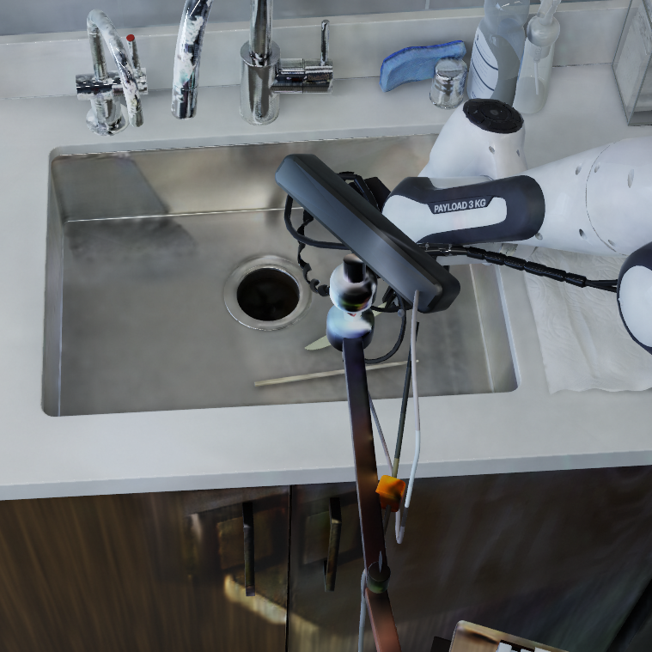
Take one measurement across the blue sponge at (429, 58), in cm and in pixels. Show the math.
True size ≈ 11.5 cm
Edge pixels: (380, 74), (465, 48)
Size in the image = √((465 - 380)² + (74 - 48)²) = 89 px
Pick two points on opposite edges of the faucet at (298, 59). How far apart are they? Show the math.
True size ≈ 12.5 cm
Edge pixels: (239, 59), (332, 59)
Size in the image = 332 - 239 = 93 px
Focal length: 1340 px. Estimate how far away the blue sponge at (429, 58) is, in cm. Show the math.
Depth = focal length · true size / size in the image = 1340 · 11.5 / 89 = 173.1 cm
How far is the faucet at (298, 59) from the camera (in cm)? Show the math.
Depth = focal length · true size / size in the image = 1340 · 12.5 / 93 = 180.1 cm
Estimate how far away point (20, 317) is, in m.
1.650
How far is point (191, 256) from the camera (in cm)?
190.3
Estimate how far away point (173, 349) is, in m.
1.820
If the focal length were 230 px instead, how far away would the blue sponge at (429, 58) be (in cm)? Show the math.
Depth = focal length · true size / size in the image = 230 · 11.5 / 89 = 29.7 cm
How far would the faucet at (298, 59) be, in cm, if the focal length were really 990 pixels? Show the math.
Depth = focal length · true size / size in the image = 990 · 12.5 / 93 = 133.1 cm
